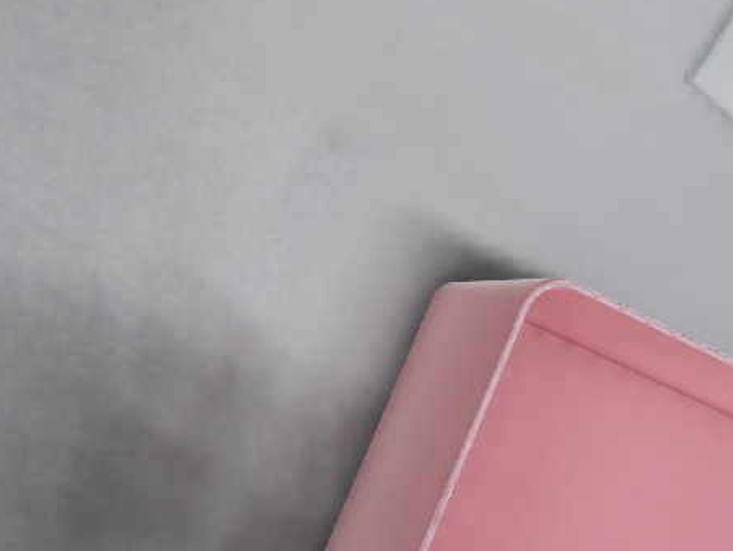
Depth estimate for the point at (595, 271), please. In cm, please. 36.7
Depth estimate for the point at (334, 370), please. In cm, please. 33.8
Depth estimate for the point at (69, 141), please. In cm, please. 30.8
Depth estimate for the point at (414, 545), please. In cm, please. 24.7
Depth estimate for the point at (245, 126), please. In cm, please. 32.4
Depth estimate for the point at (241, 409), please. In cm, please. 32.9
